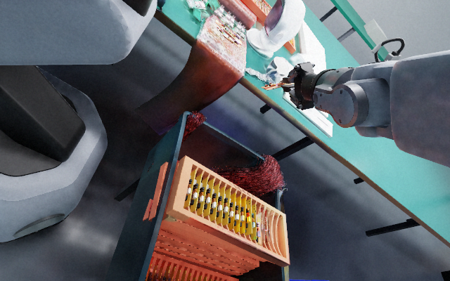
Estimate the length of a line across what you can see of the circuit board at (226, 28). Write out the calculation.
Actual span ~ 10.3 cm
Opposite edges: (215, 19), (241, 41)
Apparent span = sqrt((241 - 215)**2 + (41 - 19)**2) = 34 px
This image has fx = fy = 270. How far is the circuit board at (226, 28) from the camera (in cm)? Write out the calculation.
Depth = focal length * actual span / apparent span = 270 * 10.3 / 34 = 81.8 cm
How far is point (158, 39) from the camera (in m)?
1.831
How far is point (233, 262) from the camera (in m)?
0.780
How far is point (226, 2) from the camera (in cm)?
84.5
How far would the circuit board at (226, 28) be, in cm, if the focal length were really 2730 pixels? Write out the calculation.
Depth = focal length * actual span / apparent span = 2730 * 10.3 / 34 = 827.0 cm
